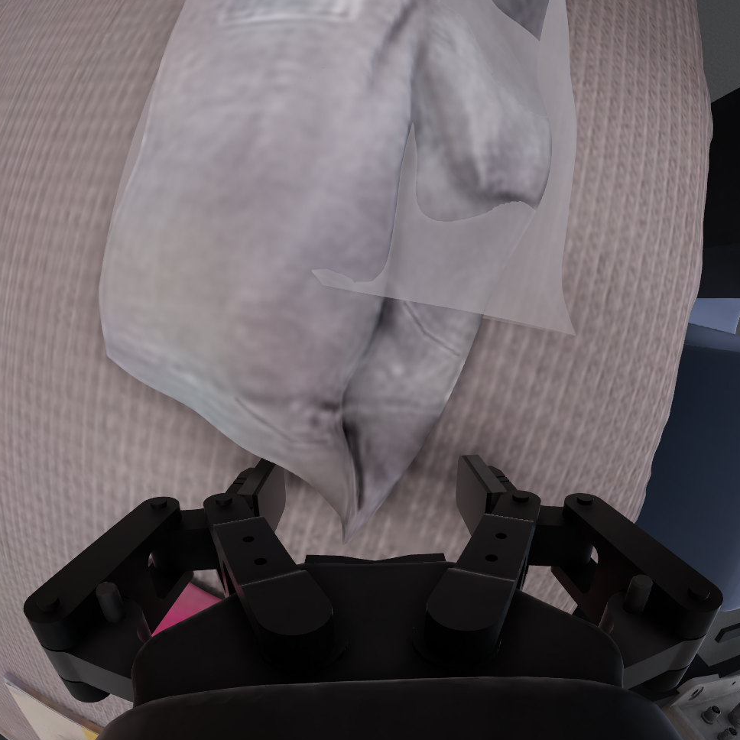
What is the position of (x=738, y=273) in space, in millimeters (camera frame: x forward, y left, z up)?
(241, -326, 84)

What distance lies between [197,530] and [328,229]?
90 mm

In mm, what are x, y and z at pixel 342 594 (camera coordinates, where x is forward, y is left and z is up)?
(68, 5, -43)

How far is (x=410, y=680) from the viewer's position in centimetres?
2.4

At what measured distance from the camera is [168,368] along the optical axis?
138 millimetres

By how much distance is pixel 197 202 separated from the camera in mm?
102

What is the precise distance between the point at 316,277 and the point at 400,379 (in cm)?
5.6

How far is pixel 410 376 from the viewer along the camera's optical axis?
14.9cm

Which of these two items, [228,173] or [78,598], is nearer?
[78,598]

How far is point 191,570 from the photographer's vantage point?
96 mm

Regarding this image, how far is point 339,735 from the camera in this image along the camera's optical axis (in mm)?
18

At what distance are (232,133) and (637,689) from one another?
41.7 cm

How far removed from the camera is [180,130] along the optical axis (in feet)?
0.344

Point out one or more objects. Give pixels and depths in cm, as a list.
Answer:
- translucent plastic bag (503,253): 12.1 cm

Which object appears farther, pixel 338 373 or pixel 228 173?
pixel 338 373

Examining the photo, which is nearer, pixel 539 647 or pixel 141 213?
pixel 539 647

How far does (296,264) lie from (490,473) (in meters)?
0.090

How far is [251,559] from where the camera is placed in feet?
0.227
